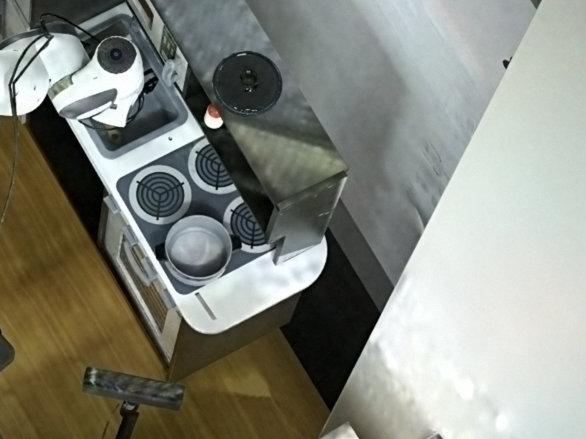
From where the picture was taken, the grey pot near <194, 254> is about 15.7 ft away.
The real-world width of the grey pot near <194, 254> is close to 0.4 ft.
